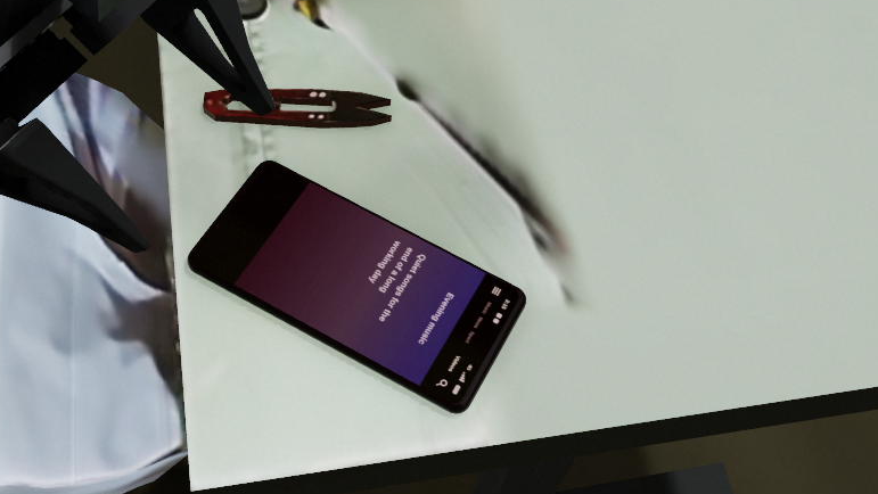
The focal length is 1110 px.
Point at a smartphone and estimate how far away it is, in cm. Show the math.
Position in the image: (423, 319)
Edge pixels: (224, 208), (496, 357)
Size in the image = √((496 − 224)² + (357 − 208)²) = 310 px
Actual size ≈ 16.0 cm
Depth = focal length × actual size / size in the image = 1110 × 16.0 / 310 = 57.3 cm
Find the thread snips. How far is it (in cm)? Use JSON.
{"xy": [353, 108], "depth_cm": 61.8}
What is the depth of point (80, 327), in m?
0.715
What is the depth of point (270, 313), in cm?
54.8
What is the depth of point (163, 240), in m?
0.763
